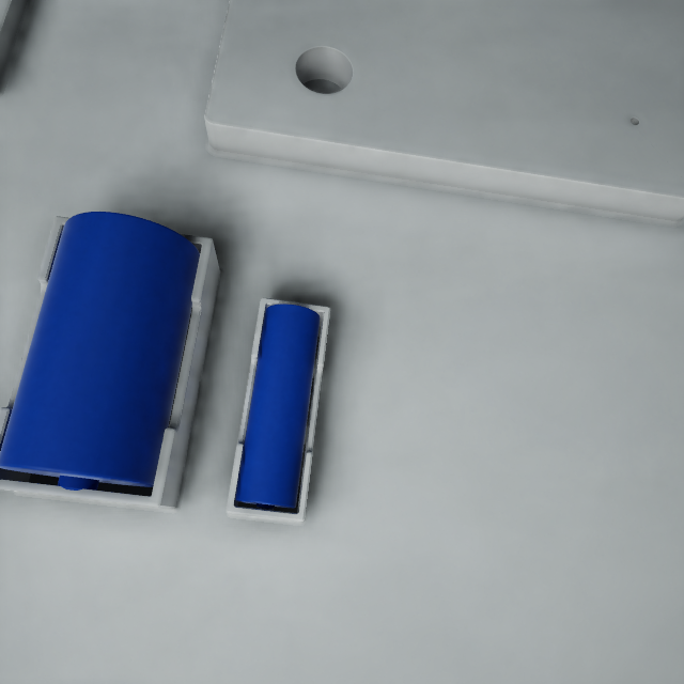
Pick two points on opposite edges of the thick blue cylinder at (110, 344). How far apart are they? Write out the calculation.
Actual size ≈ 6.2 cm
Edge pixels: (70, 490), (146, 219)
Apparent size = √((146 - 70)² + (490 - 219)²) = 281 px
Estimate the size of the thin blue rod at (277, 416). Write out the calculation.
Actual size ≈ 5.0 cm
Edge pixels: (265, 508), (292, 304)
Apparent size = √((292 - 265)² + (508 - 304)²) = 206 px
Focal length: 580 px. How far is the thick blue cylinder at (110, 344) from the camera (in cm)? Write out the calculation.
Distance = focal length · actual size / apparent size = 580 · 6.2 / 281 = 12.8 cm
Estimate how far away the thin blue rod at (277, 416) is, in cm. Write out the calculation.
Distance = focal length · actual size / apparent size = 580 · 5.0 / 206 = 14.1 cm
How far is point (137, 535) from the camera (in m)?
0.144
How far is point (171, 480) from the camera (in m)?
0.136
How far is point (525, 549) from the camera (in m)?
0.152
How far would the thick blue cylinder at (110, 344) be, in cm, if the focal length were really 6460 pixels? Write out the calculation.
Distance = focal length · actual size / apparent size = 6460 · 6.2 / 281 = 142.5 cm
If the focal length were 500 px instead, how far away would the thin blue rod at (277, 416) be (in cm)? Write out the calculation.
Distance = focal length · actual size / apparent size = 500 · 5.0 / 206 = 12.1 cm
